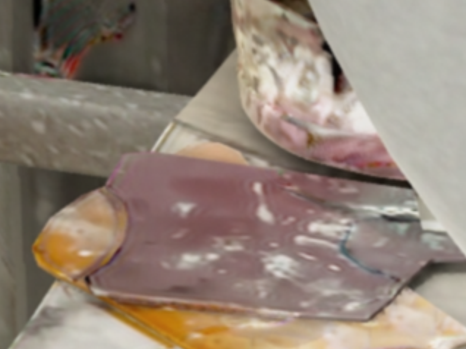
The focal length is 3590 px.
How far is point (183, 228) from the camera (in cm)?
137.2
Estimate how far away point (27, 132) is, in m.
1.641
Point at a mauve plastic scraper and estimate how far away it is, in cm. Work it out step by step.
Pixel: (292, 272)
Endpoints: (126, 223), (435, 262)
Apparent span = √((435 - 126)² + (262 - 223)²) = 311 px
Actual span ≈ 12.0 cm
Depth = focal length · actual span / apparent span = 3590 · 12.0 / 311 = 138.5 cm
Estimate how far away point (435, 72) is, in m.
0.658
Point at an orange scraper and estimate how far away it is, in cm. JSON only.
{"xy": [100, 217], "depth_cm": 138.5}
